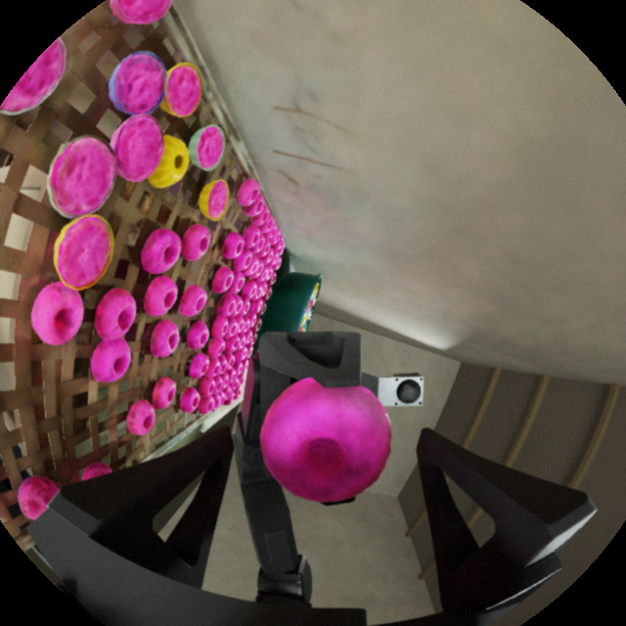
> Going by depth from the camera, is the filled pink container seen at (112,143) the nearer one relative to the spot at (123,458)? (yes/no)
Yes
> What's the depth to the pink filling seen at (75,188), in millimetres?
117 mm
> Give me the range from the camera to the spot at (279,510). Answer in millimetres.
420 mm
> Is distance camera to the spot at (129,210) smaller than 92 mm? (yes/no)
No
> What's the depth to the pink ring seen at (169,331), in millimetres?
338 mm
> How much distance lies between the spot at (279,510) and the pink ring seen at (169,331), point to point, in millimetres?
411 mm
